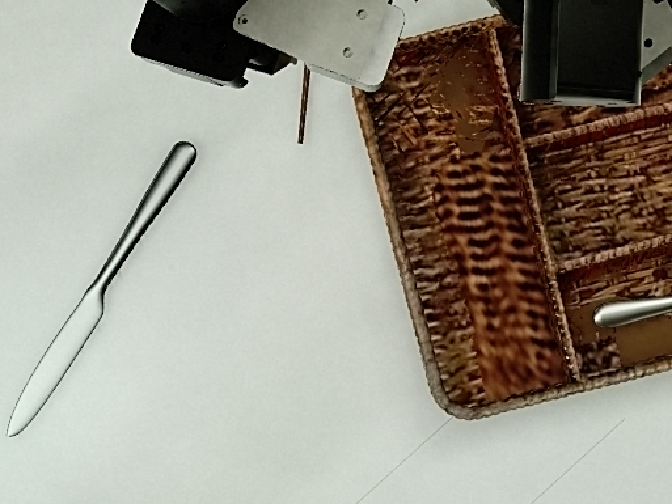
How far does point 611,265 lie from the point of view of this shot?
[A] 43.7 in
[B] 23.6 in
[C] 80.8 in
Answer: A
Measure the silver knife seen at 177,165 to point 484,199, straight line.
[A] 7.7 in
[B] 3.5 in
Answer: A
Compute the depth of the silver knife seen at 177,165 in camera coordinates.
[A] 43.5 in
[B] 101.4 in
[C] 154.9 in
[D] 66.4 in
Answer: A
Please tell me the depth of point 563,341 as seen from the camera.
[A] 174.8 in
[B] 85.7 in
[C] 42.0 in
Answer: C
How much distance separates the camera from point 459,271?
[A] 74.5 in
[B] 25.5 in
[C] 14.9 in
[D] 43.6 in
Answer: D
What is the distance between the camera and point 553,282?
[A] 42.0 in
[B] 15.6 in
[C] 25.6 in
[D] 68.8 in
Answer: A
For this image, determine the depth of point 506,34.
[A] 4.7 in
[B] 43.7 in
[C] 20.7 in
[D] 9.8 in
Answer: B
